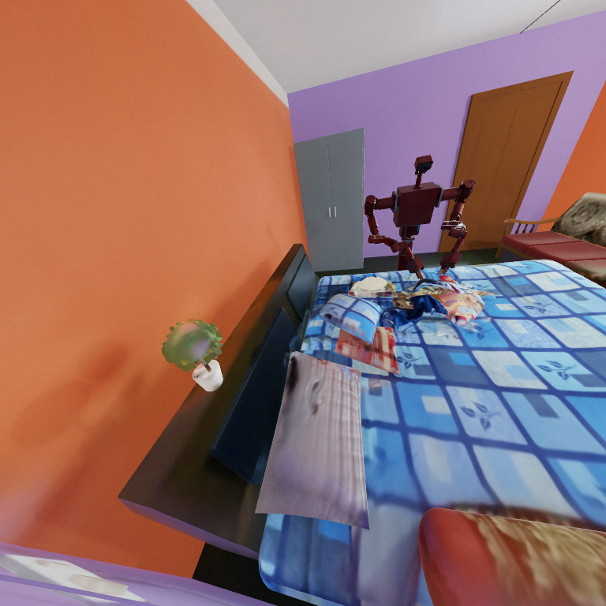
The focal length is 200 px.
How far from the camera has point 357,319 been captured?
1110mm

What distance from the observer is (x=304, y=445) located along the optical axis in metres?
0.69

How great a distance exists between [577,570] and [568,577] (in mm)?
29

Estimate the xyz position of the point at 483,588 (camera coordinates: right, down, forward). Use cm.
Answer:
(37.9, 60.0, 41.6)

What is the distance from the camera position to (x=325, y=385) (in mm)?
871

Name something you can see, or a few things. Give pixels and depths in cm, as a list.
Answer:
- dark blue cloth [400,317]: 128.6 cm
- pink striped pillow [304,481]: 62.4 cm
- red striped pillow [382,354]: 103.4 cm
- blue patterned pillow [357,316]: 114.1 cm

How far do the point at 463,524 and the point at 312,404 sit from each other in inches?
19.76

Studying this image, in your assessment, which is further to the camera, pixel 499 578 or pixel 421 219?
pixel 421 219

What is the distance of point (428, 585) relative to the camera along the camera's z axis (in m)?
0.46

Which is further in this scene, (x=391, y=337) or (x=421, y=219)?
(x=421, y=219)

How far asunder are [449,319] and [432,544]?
104.5 centimetres

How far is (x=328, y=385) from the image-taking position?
872 millimetres

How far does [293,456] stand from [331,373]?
0.36 meters

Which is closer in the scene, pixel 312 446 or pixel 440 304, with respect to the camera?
pixel 312 446

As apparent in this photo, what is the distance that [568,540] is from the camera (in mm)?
468

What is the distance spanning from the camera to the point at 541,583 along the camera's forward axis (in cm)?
41.4

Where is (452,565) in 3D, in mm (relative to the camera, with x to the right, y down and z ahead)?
(338, 594, 447)

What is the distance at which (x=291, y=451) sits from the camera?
26.92 inches
